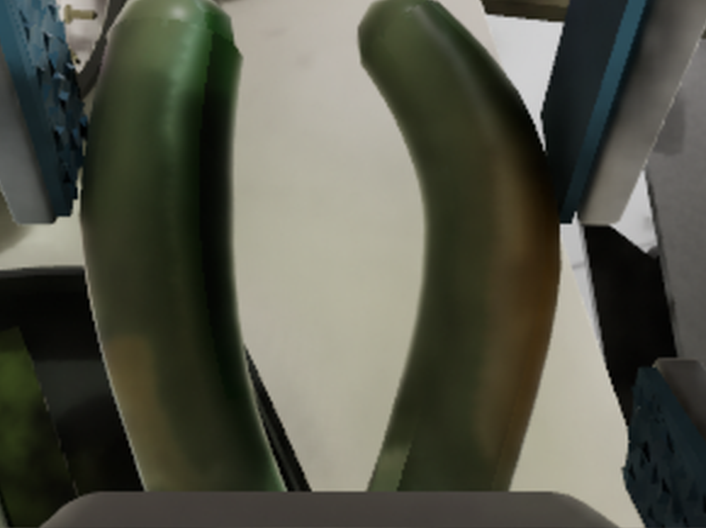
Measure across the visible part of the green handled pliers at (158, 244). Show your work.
True size ≈ 2.1 cm
Edges: (83, 252), (233, 237)
Size in pixels = √((233 - 83)² + (252 - 237)²) = 151 px
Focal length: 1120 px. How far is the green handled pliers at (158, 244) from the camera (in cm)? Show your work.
Distance = focal length · true size / size in pixels = 1120 · 2.1 / 151 = 15.6 cm
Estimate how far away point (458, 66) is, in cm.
15.7
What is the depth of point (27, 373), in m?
0.20
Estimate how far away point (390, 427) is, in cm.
15.0
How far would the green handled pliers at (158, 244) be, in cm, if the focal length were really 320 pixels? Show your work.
Distance = focal length · true size / size in pixels = 320 · 2.1 / 151 = 4.5 cm
